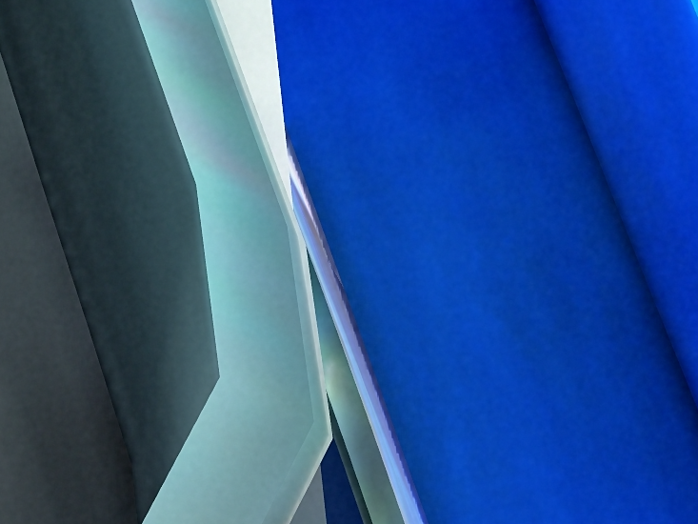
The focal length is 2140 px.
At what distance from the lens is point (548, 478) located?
0.338m

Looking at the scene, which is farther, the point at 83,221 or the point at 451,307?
the point at 451,307

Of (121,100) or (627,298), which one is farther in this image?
(627,298)

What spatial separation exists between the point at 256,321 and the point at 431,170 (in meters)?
0.212

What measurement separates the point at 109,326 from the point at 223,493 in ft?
0.311

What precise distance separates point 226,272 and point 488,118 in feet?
0.709

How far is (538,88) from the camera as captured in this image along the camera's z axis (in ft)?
1.186

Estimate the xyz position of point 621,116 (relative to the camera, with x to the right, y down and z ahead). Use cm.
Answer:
(4.3, -2.3, 34.0)

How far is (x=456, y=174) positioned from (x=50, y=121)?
0.433 feet

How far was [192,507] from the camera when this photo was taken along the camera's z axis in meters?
0.142

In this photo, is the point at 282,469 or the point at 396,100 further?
the point at 396,100

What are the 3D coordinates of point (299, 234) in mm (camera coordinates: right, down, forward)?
(-3, -2, 150)

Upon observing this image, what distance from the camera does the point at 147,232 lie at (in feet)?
0.598

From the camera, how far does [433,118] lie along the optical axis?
1.180ft

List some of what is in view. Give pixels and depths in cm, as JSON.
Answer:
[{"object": "grey-teal crate", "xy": [106, 50], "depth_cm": 17.5}]

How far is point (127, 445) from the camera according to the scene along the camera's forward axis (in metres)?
0.254

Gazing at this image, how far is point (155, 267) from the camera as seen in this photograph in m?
0.183

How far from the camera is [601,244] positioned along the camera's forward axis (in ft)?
1.154
